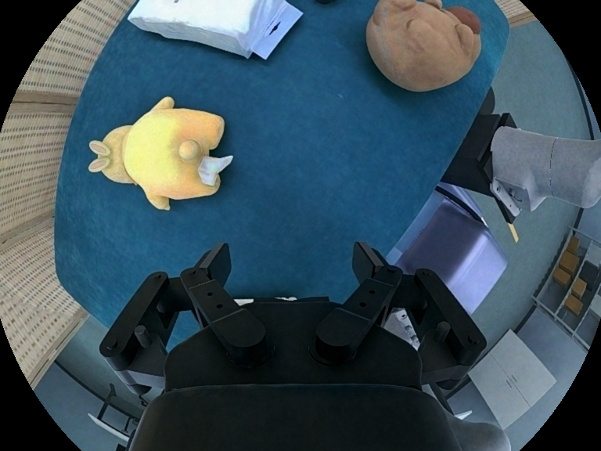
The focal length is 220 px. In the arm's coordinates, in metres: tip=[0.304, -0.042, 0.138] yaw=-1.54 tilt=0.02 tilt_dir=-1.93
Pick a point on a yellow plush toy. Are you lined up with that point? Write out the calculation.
Yellow plush toy: pixel (153, 163)
Where the gripper would land: (288, 198)
Offset right in the picture ≈ -0.156 m
Offset up in the picture ≈ 0.068 m
Picture right, in the arm's axes = (cos(yaw), sin(yaw)) = (cos(-1.54), sin(-1.54)) = (0.031, -1.000)
Picture up, in the arm's axes = (-sin(yaw), cos(yaw)) = (1.000, 0.031)
Move = offset right × picture right + offset up × picture up = -0.156 × (0.031, -1.000) + 0.068 × (1.000, 0.031) = (0.063, 0.158) m
Target = tip + move = (0.304, -0.042) + (0.063, 0.158) = (0.367, 0.116) m
Length of the move = √(0.063² + 0.158²) = 0.170 m
Lined up (within 0.02 m)? 0.170 ≥ 0.02, so no
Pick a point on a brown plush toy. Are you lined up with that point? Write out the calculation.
Brown plush toy: pixel (396, 29)
Where the gripper would land: (288, 198)
Offset right in the picture ≈ 0.122 m
Offset up in the picture ≈ 0.229 m
Picture right, in the arm's axes = (cos(yaw), sin(yaw)) = (cos(-1.54), sin(-1.54)) = (0.031, -1.000)
Picture up, in the arm's axes = (-sin(yaw), cos(yaw)) = (1.000, 0.031)
Move = offset right × picture right + offset up × picture up = 0.122 × (0.031, -1.000) + 0.229 × (1.000, 0.031) = (0.233, -0.115) m
Target = tip + move = (0.304, -0.042) + (0.233, -0.115) = (0.537, -0.157) m
Length of the move = √(0.233² + (-0.115)²) = 0.260 m
Lined up (within 0.02 m)? 0.260 ≥ 0.02, so no
